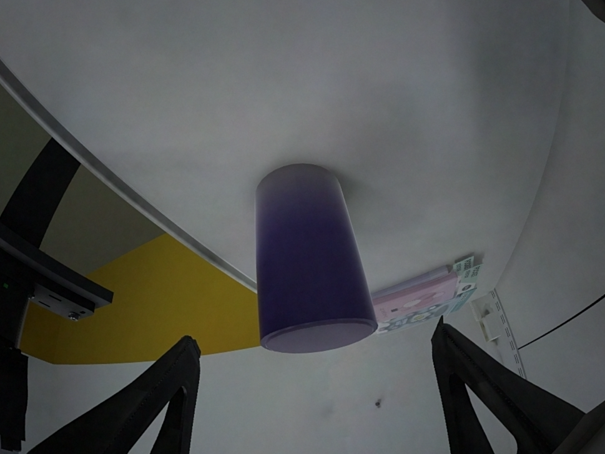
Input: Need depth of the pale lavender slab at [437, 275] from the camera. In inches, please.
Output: 10.7 in
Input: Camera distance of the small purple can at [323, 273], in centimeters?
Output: 10.7 cm
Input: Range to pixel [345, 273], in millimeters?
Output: 111 mm
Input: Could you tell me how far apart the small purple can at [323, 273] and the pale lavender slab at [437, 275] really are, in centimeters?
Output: 21.6 cm
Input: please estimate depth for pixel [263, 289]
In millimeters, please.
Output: 115 mm
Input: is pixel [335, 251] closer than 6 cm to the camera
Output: no
